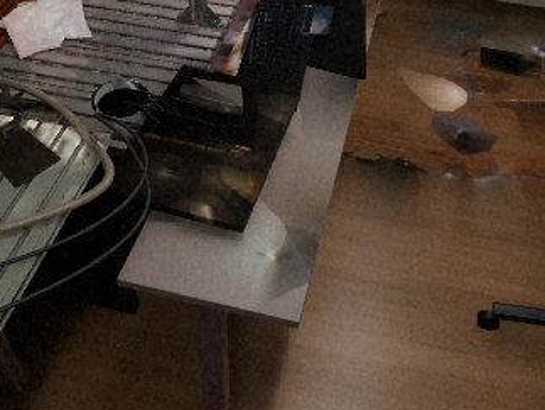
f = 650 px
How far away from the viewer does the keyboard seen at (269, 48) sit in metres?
1.25 meters or so.
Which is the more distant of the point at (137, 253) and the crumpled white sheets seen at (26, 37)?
The crumpled white sheets seen at (26, 37).
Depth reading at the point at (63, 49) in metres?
I'd say 1.23 meters.
